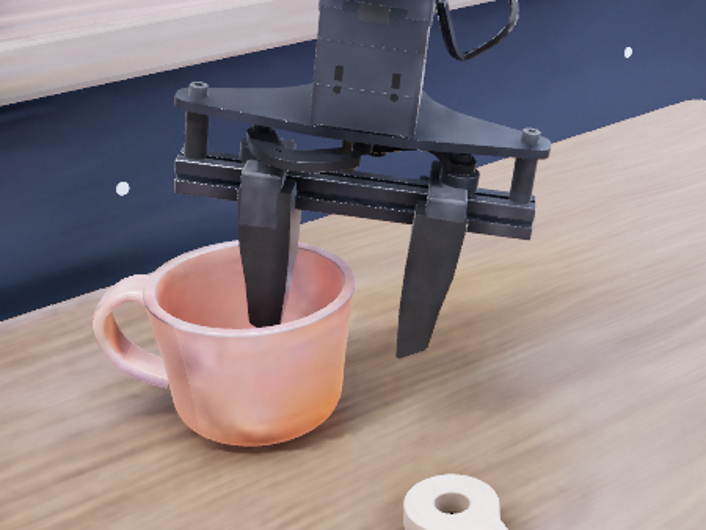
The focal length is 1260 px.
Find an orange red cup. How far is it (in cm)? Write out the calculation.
Pixel: (209, 345)
Edge pixels: (95, 339), (346, 345)
Size in pixels = sqrt((346 - 95)^2 + (345 - 339)^2) = 251 px
True size: about 7.2 cm
Distance from the camera = focal length * true size / size in pixels = 1260 * 7.2 / 251 = 36.1 cm
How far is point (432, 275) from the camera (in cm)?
34.7
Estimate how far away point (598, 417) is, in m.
0.379
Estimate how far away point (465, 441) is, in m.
0.367
